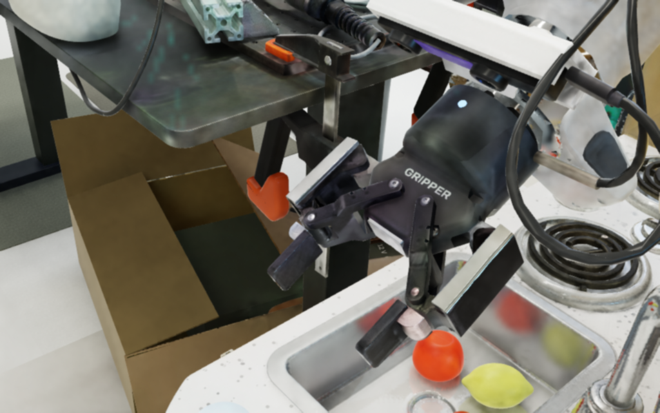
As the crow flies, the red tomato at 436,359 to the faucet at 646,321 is 24.7 centimetres.
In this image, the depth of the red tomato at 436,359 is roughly 64.6 centimetres.
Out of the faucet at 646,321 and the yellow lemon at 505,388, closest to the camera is the faucet.
